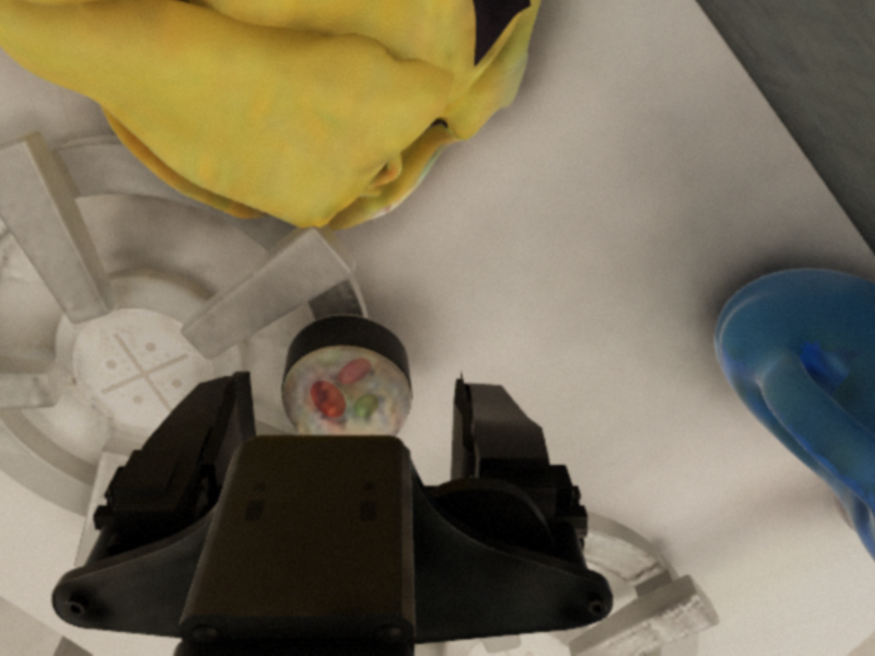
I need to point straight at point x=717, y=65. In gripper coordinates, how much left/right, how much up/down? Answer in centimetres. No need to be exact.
right 9 centimetres; up 8 centimetres
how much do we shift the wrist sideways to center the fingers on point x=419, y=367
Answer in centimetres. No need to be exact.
right 2 centimetres
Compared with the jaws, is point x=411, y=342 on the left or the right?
right
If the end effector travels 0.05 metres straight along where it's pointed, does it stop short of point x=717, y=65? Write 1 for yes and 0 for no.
0
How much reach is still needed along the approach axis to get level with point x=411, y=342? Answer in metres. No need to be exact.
0.03 metres
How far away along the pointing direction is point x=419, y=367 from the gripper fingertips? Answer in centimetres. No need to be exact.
3 centimetres
